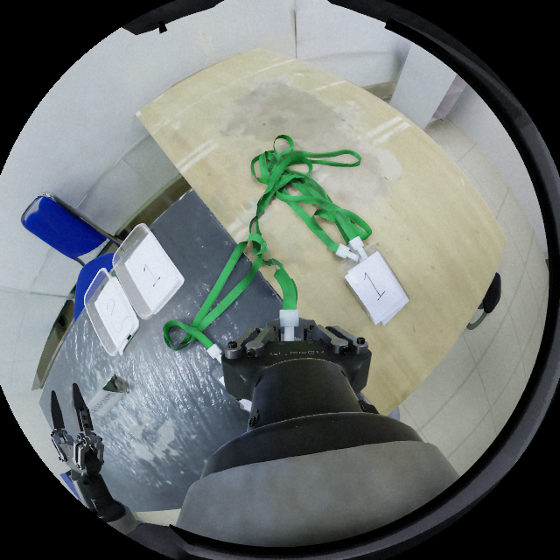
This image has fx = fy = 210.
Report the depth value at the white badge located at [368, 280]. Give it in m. The depth is 0.321 m.
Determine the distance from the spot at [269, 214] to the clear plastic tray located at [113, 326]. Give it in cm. I'd say 41.7 cm.
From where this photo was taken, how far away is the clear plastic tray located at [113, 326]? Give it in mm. It's 345 mm away.
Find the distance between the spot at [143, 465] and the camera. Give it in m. That's 0.292 m.
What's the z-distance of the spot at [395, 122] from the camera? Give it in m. I'd estimate 0.380 m.
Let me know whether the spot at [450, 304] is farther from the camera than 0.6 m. nope
